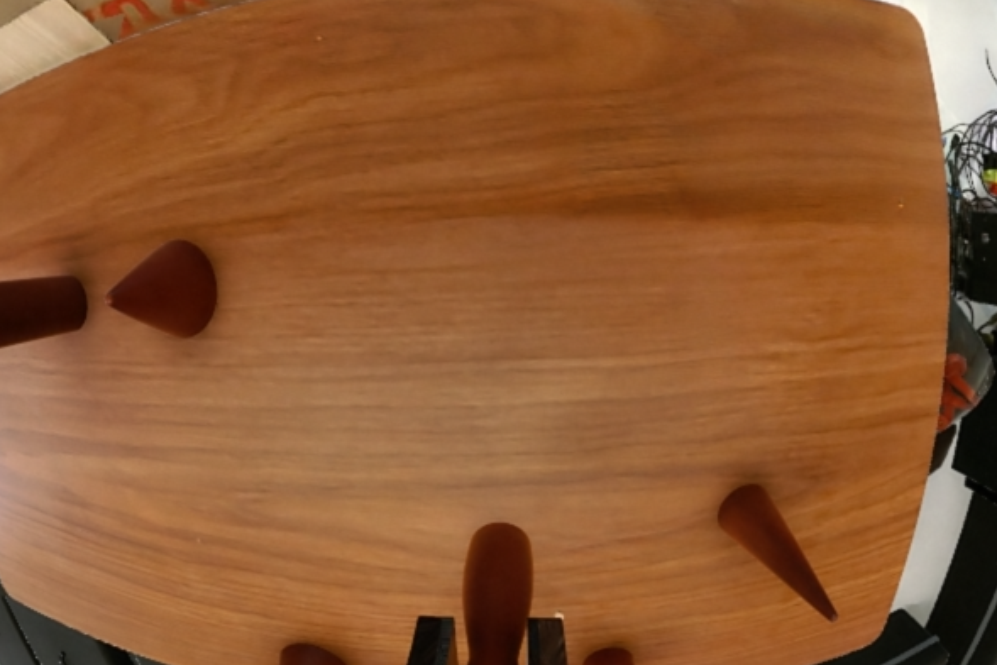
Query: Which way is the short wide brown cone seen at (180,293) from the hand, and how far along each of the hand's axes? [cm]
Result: 11.8 centimeters to the left, 6.6 centimeters up, 7.8 centimeters forward.
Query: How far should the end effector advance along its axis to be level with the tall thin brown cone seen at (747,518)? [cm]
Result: 7.6 centimeters.
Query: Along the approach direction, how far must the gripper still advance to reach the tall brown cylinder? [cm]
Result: 7.8 centimeters.
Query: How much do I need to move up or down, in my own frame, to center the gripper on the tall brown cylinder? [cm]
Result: 5.7 centimeters up.
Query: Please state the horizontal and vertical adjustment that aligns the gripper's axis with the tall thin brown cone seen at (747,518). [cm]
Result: 9.2 centimeters to the right, 1.8 centimeters down.
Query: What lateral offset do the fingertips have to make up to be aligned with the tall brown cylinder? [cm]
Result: 19.1 centimeters to the left.
